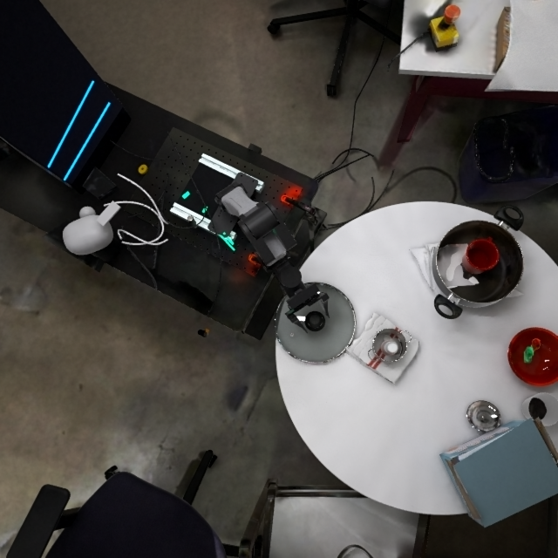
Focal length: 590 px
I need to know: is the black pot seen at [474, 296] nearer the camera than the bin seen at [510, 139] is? Yep.
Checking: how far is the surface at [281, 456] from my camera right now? Approx. 2.42 m.
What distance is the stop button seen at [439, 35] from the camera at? Approx. 1.90 m.
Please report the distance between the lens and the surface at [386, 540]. Approx. 1.78 m.
